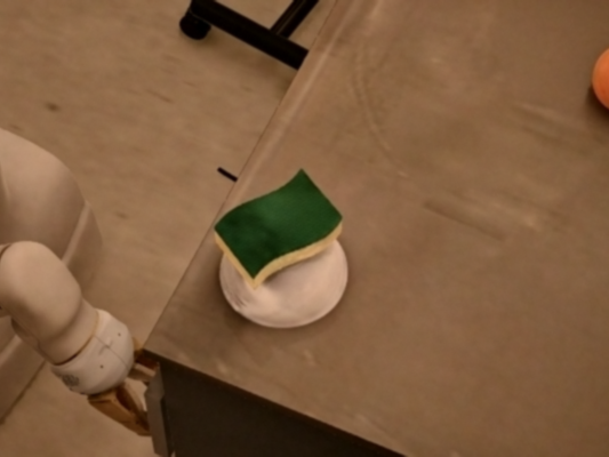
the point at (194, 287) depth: 2.01 m.
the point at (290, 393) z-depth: 1.94 m.
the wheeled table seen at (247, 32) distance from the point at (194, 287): 1.17 m.
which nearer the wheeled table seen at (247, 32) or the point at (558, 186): The point at (558, 186).
